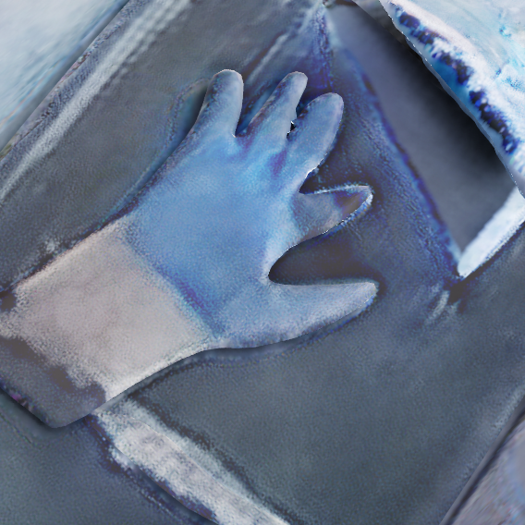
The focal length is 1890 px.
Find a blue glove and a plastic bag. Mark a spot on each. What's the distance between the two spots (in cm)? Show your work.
Blue glove: pixel (186, 224), depth ≈ 110.1 cm
Plastic bag: pixel (451, 13), depth ≈ 111.4 cm
Gap across the image ≈ 19.9 cm
Depth gap = 111.4 − 110.1 = 1.3 cm
Straight-line distance = √(gap across the image² + depth gap²) = √(19.9² + 1.3²) = 19.9 cm
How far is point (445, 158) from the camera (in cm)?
113.2
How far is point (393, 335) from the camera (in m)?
1.099
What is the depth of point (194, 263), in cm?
109.6
